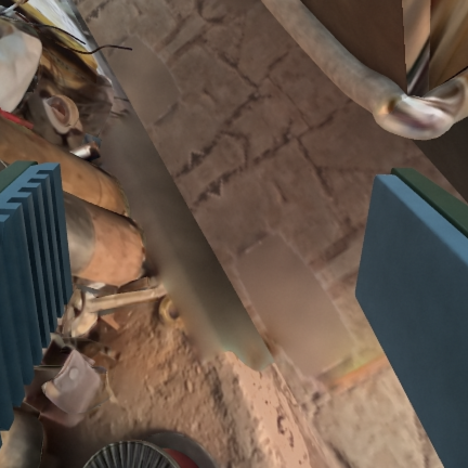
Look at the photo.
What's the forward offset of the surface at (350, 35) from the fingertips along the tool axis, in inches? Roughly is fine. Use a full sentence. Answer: Counting only the direction the gripper points, the surface at (350, 35) is ahead of the jaw tips by 13 in.
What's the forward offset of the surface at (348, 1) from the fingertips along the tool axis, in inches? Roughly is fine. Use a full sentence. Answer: Counting only the direction the gripper points, the surface at (348, 1) is ahead of the jaw tips by 11 in.
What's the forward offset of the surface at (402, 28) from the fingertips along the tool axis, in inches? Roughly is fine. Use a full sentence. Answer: Counting only the direction the gripper points, the surface at (402, 28) is ahead of the jaw tips by 9 in.
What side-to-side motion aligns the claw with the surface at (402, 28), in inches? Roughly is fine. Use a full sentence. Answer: Laterally, the surface at (402, 28) lies away from the gripper tips by 4 in to the right.
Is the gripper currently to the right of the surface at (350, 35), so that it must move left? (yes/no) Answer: no
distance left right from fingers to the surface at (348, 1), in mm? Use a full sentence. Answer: The off-center distance of the surface at (348, 1) from the gripper centerline is 92 mm to the right.
